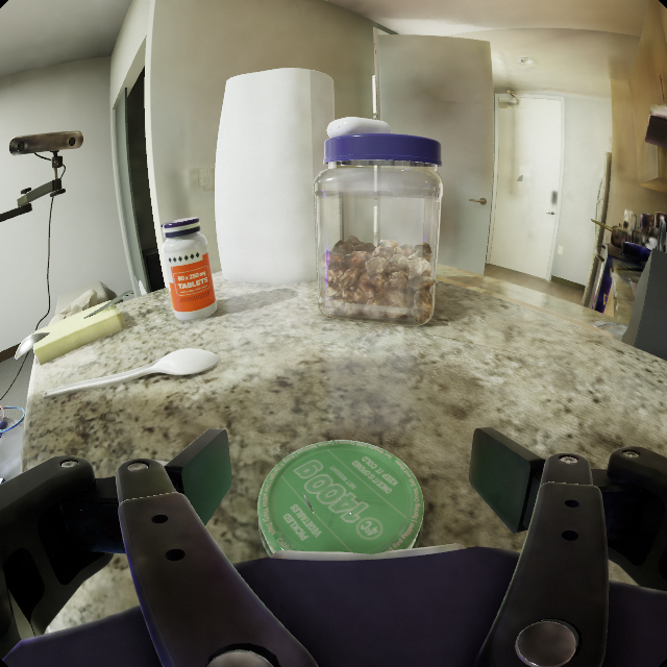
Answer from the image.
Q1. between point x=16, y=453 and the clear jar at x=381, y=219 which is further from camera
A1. Point x=16, y=453.

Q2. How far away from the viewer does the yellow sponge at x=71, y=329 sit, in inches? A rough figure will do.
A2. 11 inches.

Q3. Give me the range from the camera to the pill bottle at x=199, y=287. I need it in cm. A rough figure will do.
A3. 31 centimeters.

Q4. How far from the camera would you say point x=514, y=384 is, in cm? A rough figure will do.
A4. 21 centimeters.

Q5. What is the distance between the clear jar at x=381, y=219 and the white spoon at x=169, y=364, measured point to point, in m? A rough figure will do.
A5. 0.21 meters.

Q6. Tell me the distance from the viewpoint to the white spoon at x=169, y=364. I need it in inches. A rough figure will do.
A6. 9 inches.

